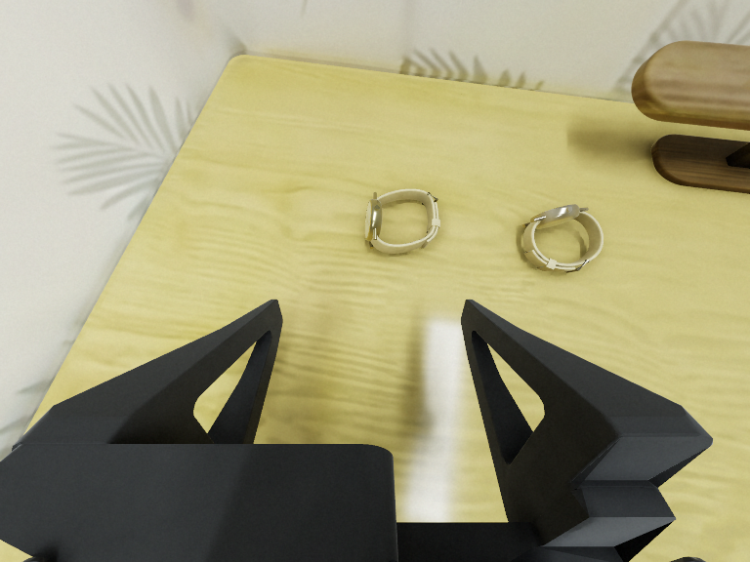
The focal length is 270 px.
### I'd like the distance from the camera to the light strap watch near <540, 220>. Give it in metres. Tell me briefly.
0.201 m.

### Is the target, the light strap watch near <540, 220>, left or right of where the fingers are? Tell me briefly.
Right, no doubt.

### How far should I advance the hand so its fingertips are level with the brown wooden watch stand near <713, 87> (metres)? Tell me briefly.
Approximately 0.126 m.

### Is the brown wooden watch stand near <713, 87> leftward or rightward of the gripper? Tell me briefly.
Looks like right.

